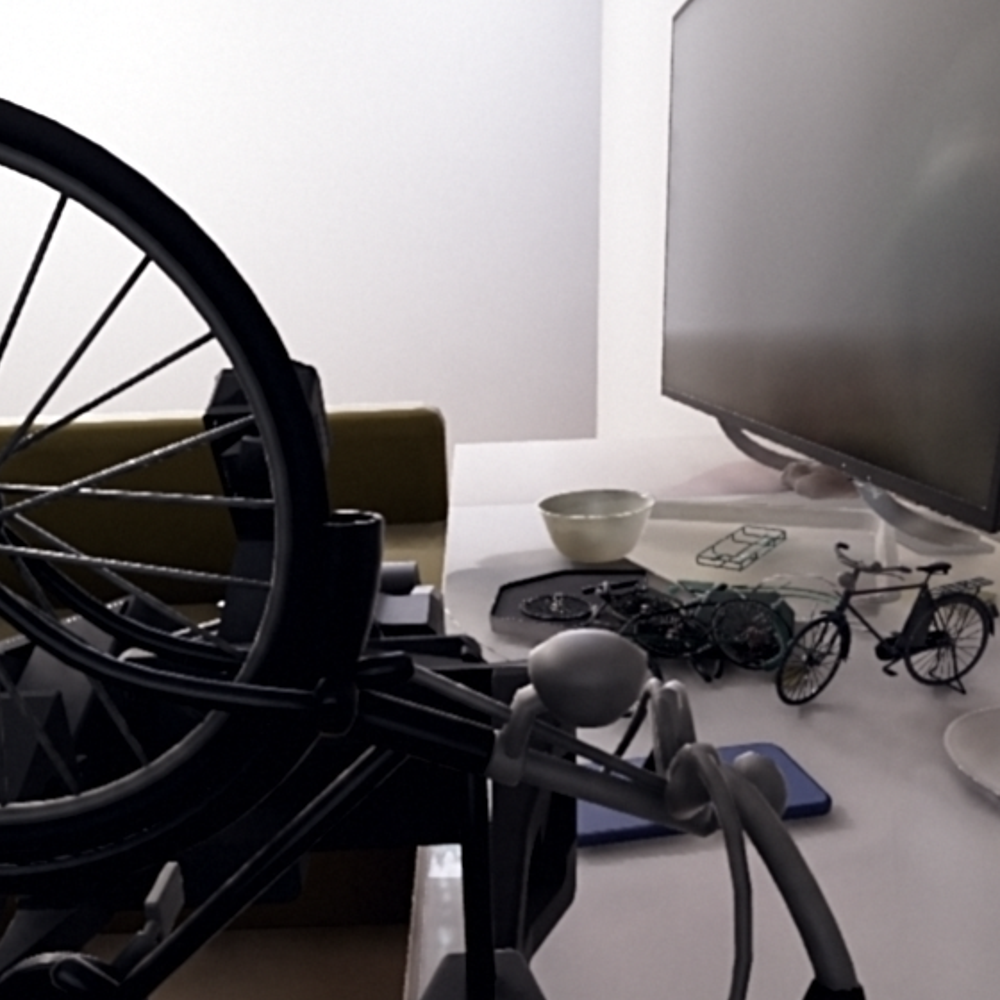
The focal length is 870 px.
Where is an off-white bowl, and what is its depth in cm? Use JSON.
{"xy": [606, 511], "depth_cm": 99.6}
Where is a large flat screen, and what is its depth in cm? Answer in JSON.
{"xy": [806, 125], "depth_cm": 88.6}
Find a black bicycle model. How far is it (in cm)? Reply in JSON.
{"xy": [925, 641], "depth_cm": 61.4}
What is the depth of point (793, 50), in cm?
90.4
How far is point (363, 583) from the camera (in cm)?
7.8
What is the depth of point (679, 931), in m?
0.398
